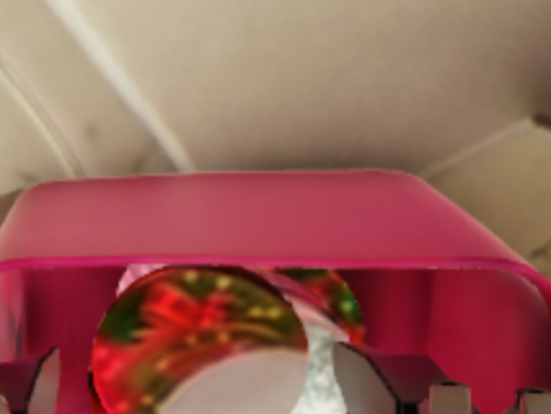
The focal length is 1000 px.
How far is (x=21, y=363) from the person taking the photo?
7.67 inches

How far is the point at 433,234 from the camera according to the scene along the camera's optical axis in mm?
216

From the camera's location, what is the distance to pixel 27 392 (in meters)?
0.177

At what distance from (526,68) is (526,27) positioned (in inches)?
0.42

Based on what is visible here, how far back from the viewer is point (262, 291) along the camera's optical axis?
238 mm

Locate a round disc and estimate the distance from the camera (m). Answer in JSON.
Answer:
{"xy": [177, 373], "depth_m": 0.243}

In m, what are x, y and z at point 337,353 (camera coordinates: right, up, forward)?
(0.014, -0.033, 0.229)

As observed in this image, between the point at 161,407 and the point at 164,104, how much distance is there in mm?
75

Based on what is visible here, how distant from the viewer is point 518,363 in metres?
0.227

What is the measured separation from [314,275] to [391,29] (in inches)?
2.53

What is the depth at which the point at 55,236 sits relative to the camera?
0.687 ft

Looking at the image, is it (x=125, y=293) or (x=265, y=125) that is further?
(x=265, y=125)

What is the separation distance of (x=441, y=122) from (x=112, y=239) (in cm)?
9.8

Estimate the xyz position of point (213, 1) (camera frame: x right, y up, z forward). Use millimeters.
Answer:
(-15, 51, 243)

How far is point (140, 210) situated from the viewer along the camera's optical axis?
228 mm

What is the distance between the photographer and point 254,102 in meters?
0.254
